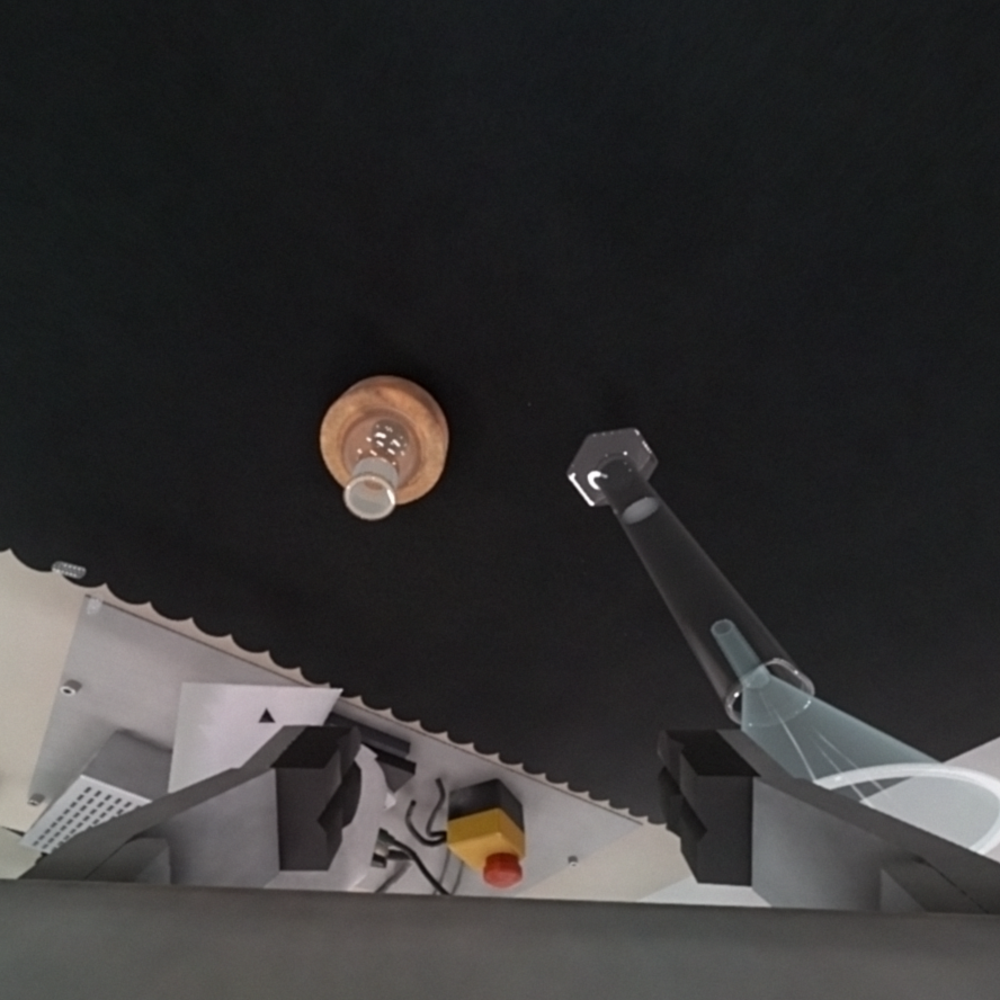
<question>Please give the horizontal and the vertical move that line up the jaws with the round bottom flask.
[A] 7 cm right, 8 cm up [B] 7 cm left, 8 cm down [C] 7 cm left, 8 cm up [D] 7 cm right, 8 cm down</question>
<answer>[C] 7 cm left, 8 cm up</answer>
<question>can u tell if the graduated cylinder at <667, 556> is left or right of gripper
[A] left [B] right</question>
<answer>[B] right</answer>
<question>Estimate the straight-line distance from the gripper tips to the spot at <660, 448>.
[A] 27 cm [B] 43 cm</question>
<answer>[A] 27 cm</answer>
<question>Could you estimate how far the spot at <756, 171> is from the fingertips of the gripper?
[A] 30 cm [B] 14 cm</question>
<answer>[A] 30 cm</answer>
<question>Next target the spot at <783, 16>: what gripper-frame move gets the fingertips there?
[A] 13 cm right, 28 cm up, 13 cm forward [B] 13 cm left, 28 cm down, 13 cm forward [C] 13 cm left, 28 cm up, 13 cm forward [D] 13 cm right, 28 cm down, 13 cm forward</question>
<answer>[A] 13 cm right, 28 cm up, 13 cm forward</answer>
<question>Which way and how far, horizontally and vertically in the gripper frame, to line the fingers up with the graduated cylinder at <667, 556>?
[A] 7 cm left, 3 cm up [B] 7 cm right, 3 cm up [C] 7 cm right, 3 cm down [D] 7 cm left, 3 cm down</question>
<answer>[B] 7 cm right, 3 cm up</answer>
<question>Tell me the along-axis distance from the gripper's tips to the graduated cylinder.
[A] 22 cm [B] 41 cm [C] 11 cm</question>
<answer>[C] 11 cm</answer>
